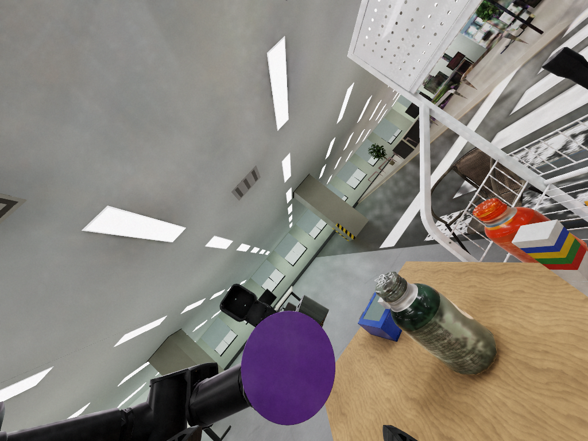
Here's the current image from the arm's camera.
Query: The disc at (276, 363) to the point at (37, 199), how far in inches?
Result: distance from the disc at (276, 363) to the point at (37, 199) is roughly 75.7 inches
Query: How far away does the disc at (276, 363) sit from the point where this was shot in inches?
Result: Relative to the camera, the disc at (276, 363) sits at a depth of 5.3 inches.
Query: Which is more close to camera, the white wire rack at (413, 83) or the bottle at (413, 309)?
Result: Comparing how far the white wire rack at (413, 83) and the bottle at (413, 309) are from the camera, the nearer is the bottle.
Query: Straight-line distance, the bottle at (413, 309) to the point at (444, 417) in inches?
Result: The estimated distance from the point at (444, 417) to the bottle at (413, 309) is 4.8 inches.
Query: I want to know how far the white wire rack at (413, 83) is from the point at (23, 11). [inches]
Result: The real-world distance between the white wire rack at (413, 83) and the point at (23, 11) is approximately 58.2 inches.
Query: From where this photo was taken, how far away is the point at (23, 11) in inches?
Result: The camera sees the point at (23, 11) at a depth of 31.5 inches.
Query: Which one's further back, the point at (173, 393) or the point at (506, 314)?
Result: Of the point at (173, 393) and the point at (506, 314), the more distant from the viewpoint is the point at (173, 393).
Query: How far back from the lens is the point at (444, 417) in inches?
Result: The camera depth at the point at (444, 417) is 8.9 inches.
